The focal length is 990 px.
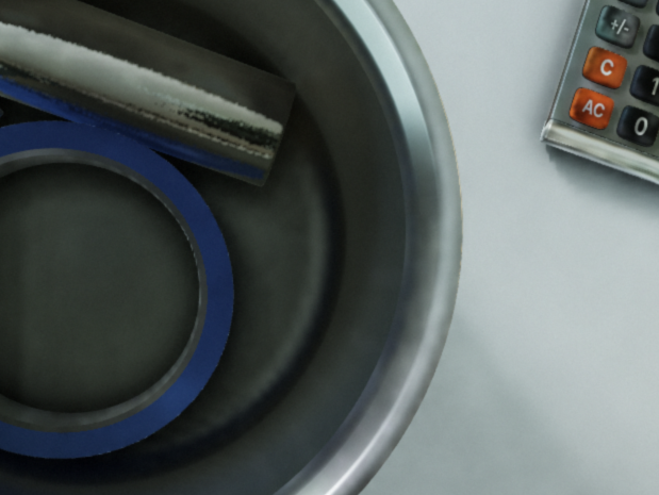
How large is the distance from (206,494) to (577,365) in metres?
0.149

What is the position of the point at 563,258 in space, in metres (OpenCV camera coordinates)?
(0.082, 0.004, 0.344)

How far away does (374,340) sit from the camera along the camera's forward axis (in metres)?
0.246

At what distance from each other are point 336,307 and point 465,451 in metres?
0.076

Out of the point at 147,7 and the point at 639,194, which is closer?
the point at 147,7

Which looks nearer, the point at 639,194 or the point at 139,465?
the point at 139,465

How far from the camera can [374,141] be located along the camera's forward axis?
0.830 ft

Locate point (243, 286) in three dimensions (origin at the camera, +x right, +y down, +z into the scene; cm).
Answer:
(-2.7, 1.3, 31.6)

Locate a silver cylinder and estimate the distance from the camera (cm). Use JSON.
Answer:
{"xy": [108, 75], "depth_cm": 27.9}

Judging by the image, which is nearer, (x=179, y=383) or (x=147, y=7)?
(x=179, y=383)

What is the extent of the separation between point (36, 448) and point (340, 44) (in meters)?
0.141

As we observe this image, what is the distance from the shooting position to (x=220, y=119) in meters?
0.283

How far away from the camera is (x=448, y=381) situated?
33.8 centimetres

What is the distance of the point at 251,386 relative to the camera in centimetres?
31.6

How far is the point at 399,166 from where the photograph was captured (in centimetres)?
23.5

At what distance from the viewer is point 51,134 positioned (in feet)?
0.931

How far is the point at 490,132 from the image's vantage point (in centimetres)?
34.0

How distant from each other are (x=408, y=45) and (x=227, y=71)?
0.079m
